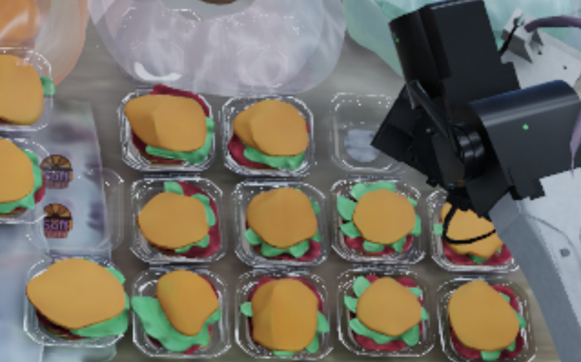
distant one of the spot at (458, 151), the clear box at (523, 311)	the clear box at (523, 311)
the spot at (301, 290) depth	5.3 feet
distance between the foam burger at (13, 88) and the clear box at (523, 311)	1.5 feet
